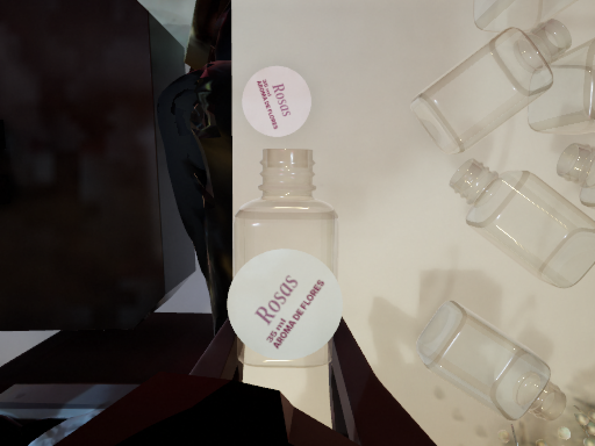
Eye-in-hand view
Is the round white label at pixel [278, 295]'s width under 6.5 centimetres? Reply YES or NO. Answer: YES
